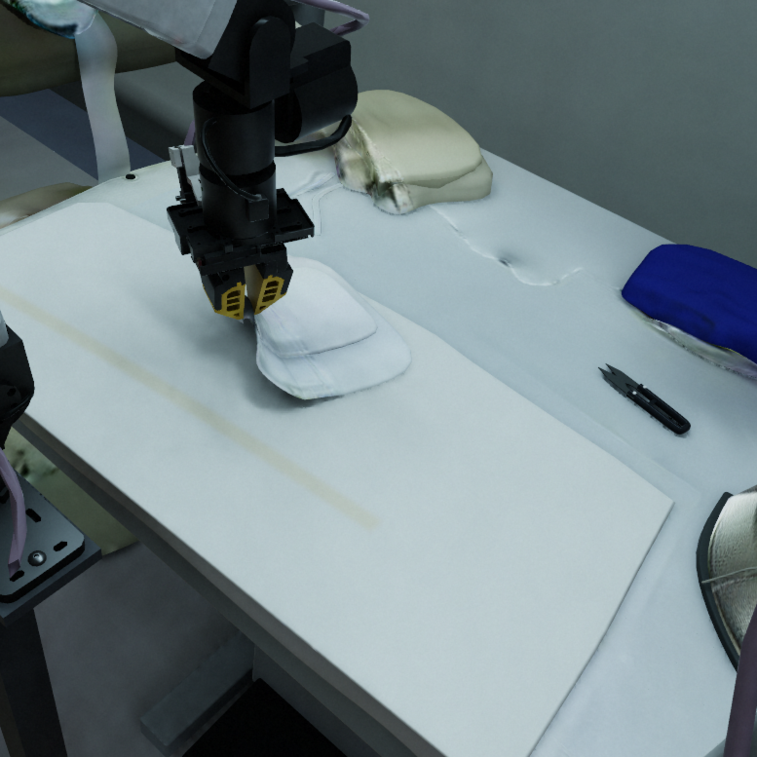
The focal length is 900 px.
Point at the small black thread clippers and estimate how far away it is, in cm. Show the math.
Location: (621, 381)
Endpoints: (613, 373), (687, 430)
Size in the image = √((687 - 613)² + (430 - 373)²) = 93 px
Physical size ≈ 8.8 cm
Distance from the camera = focal length · physical size / size in the image = 900 · 8.8 / 93 = 85.2 cm
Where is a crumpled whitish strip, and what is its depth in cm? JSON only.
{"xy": [750, 369], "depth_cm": 87.8}
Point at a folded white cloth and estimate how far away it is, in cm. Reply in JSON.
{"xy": [318, 336], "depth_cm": 82.2}
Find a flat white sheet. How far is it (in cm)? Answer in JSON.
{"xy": [396, 558], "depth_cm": 66.8}
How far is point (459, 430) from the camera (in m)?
0.773
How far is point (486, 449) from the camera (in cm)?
76.0
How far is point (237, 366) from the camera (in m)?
0.796
